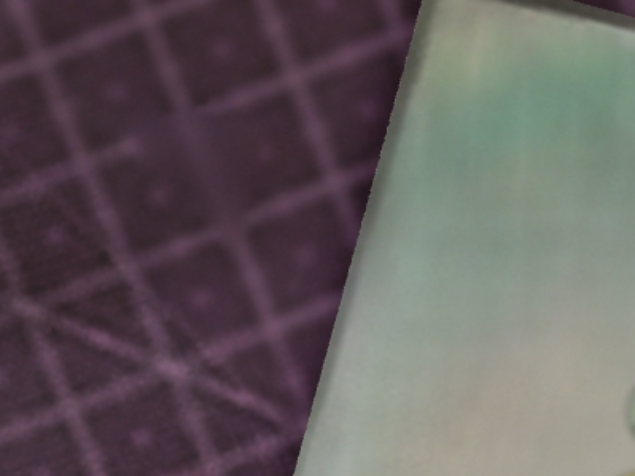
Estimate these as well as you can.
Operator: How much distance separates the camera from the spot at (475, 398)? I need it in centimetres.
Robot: 9.3 cm
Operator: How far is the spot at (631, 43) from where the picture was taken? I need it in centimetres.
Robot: 8.9 cm
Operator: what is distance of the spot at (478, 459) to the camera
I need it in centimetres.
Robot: 9.3 cm
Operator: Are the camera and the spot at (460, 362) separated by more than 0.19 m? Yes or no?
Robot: no
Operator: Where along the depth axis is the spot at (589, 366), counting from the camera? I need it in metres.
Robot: 0.092 m
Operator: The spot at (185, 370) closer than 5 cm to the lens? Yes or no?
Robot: no
